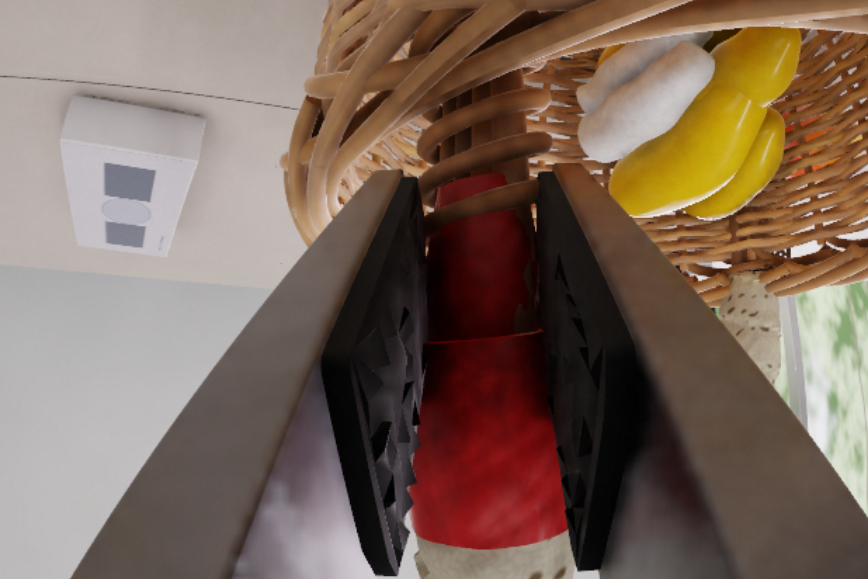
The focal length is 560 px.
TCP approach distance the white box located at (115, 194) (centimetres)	21.1
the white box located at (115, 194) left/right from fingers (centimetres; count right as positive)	-22.0
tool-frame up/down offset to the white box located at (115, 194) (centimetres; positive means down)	4.8
